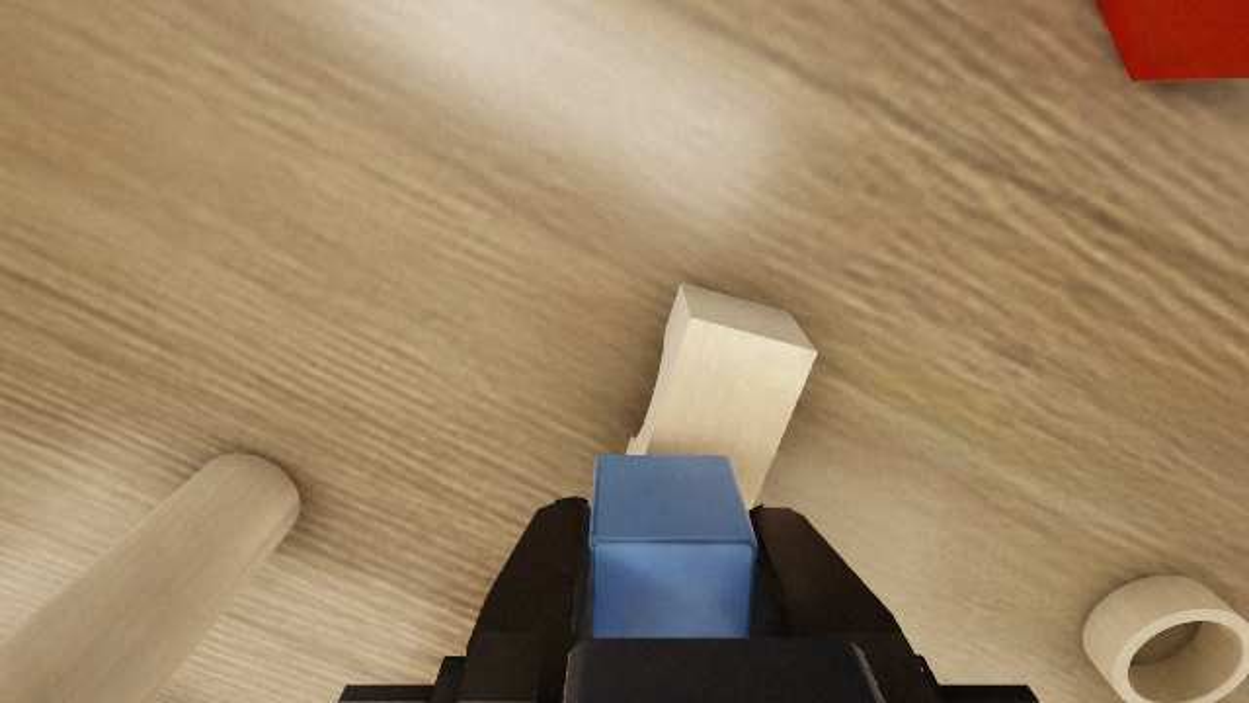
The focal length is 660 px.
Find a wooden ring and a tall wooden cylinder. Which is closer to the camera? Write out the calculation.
Wooden ring: at (1207, 657), depth ≈ 20.5 cm
Tall wooden cylinder: at (88, 651), depth ≈ 12.6 cm
Compare the depths: 12.6 < 20.5
Closer: tall wooden cylinder
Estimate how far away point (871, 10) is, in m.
0.148
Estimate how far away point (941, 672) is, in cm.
21.8
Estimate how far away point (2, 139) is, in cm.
16.0
